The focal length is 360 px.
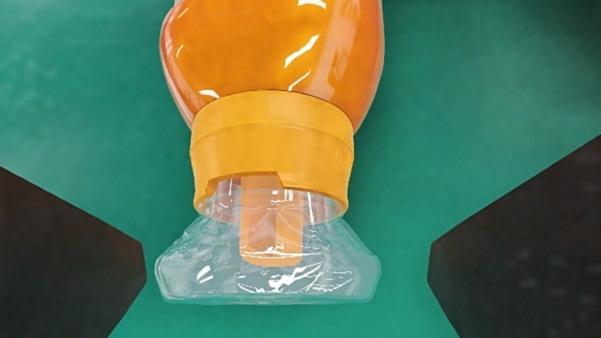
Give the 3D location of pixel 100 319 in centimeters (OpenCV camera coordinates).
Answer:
(-4.1, 3.1, 7.4)

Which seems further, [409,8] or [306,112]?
[409,8]

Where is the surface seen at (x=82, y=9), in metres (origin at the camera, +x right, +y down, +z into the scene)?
(-0.158, -0.115, 0.262)

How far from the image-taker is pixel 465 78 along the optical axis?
0.151m

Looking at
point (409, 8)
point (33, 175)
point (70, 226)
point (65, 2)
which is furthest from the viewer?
point (65, 2)

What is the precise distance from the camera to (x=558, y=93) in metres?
0.138

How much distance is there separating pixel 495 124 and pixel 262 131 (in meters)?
0.096

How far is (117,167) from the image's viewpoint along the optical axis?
194mm

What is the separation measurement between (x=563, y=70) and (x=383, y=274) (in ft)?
0.345

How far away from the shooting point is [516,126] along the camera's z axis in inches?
5.43

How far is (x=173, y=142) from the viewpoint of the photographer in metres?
0.188

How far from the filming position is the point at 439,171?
14.1cm

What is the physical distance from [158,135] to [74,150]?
2.26 inches

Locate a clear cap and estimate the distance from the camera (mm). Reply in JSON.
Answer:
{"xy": [273, 241], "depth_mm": 84}

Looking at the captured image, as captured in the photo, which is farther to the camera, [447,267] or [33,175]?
[33,175]

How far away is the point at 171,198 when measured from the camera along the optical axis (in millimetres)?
176

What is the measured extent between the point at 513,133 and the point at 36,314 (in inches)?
5.94

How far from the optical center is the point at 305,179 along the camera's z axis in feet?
0.324
